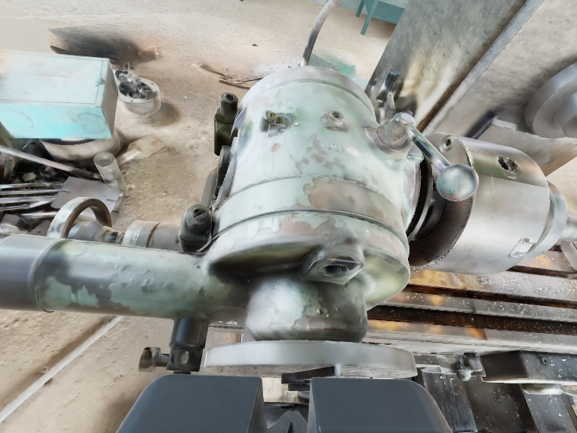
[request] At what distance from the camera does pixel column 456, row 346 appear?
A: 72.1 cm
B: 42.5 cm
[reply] B: 42.5 cm
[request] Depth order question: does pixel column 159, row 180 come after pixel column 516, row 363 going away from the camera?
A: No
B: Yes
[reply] B: Yes
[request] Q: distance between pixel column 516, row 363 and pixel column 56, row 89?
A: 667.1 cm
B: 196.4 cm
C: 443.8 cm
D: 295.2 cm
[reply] B: 196.4 cm
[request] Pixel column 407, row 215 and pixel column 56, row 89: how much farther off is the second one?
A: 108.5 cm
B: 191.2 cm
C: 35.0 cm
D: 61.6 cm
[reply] A: 108.5 cm
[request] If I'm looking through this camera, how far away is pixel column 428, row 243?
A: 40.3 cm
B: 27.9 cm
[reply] B: 27.9 cm
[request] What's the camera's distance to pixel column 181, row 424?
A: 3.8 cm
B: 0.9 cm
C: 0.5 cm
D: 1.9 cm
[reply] A: 3.8 cm
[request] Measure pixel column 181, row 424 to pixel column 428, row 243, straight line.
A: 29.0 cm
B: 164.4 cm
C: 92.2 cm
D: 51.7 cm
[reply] A: 29.0 cm
